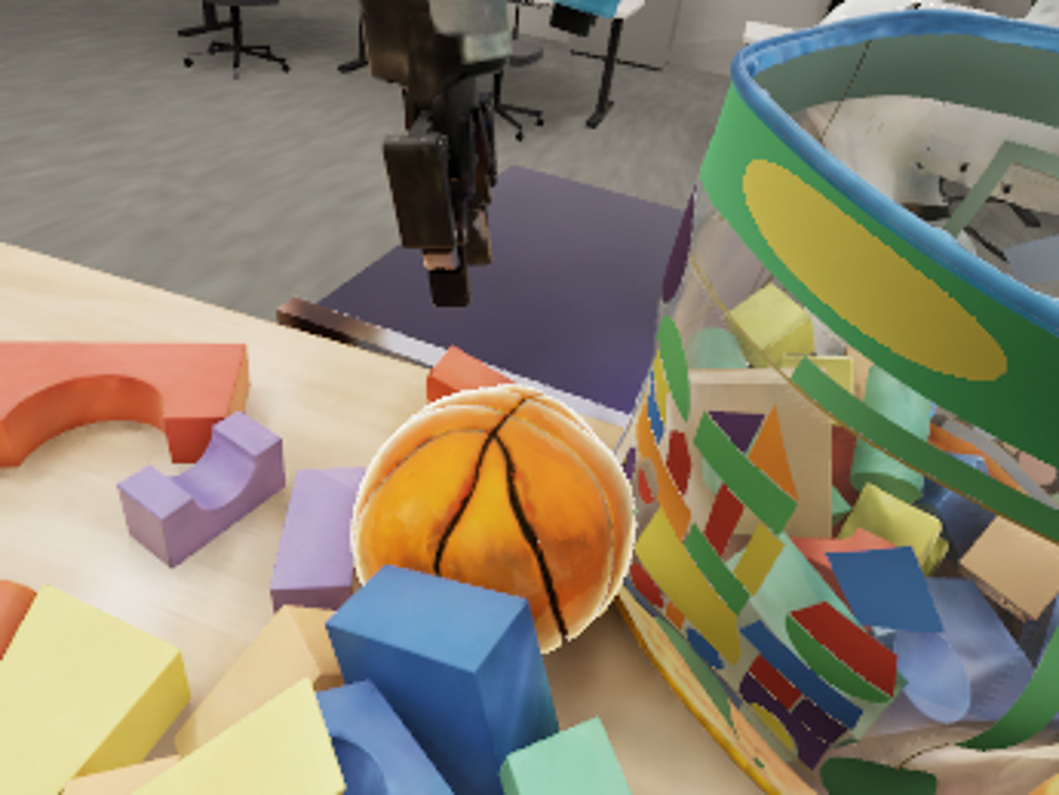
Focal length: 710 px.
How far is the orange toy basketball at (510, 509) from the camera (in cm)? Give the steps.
True size ≈ 13.0 cm
Edge pixels: (374, 458), (632, 556)
Apparent size = √((632 − 374)² + (556 − 458)²) = 276 px
Depth = focal length × true size ÷ apparent size = 710 × 13.0 ÷ 276 = 33.4 cm
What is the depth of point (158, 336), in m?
0.527
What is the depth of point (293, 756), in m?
0.213
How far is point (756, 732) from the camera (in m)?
0.305
